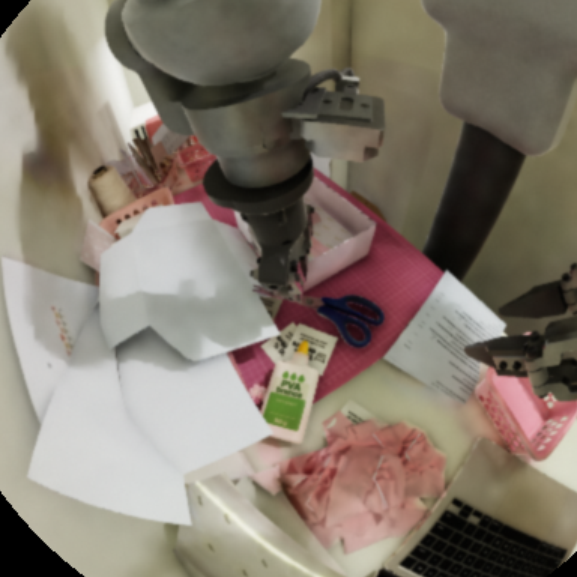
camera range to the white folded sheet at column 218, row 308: 337 millimeters
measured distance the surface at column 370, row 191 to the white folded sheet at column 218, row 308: 1186 millimeters
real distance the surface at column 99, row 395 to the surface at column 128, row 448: 70 millimeters
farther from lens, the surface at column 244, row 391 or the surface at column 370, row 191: the surface at column 370, row 191
